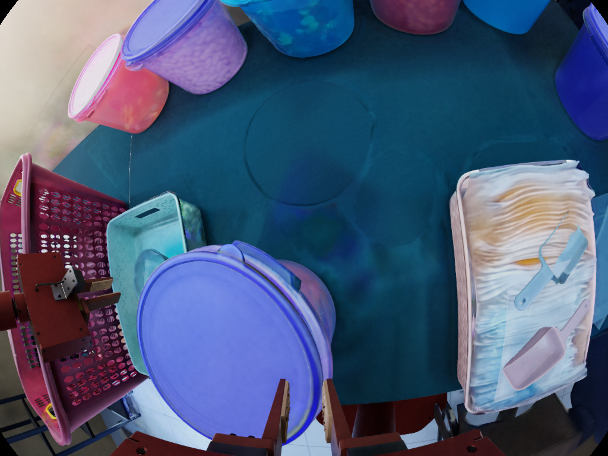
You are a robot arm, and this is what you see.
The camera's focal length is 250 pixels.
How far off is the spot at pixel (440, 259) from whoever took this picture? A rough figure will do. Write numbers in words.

Thirty-two centimetres

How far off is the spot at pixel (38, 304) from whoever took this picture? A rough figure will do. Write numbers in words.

Seventeen centimetres

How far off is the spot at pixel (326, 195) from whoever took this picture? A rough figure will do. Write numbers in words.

Thirty-seven centimetres

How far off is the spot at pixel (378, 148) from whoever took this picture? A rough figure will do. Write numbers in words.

Thirty-five centimetres

